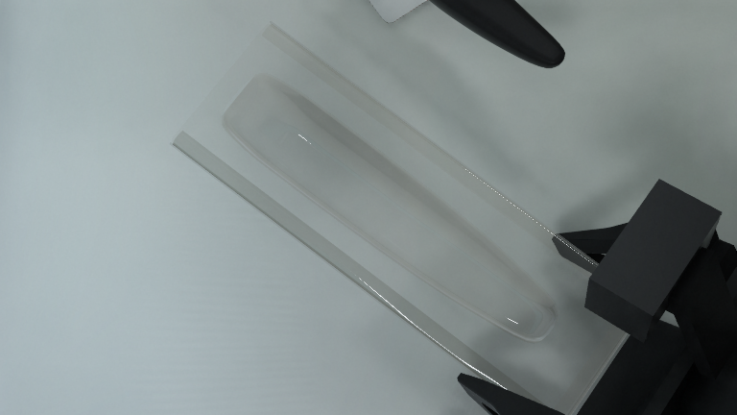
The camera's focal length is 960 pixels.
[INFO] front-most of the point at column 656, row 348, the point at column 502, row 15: point at column 656, row 348
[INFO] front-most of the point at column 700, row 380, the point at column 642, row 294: point at column 642, row 294
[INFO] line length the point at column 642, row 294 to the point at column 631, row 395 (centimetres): 7.2
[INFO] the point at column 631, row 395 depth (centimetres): 34.8
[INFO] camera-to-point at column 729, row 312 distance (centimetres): 31.7
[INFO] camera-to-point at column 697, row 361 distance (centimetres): 32.1
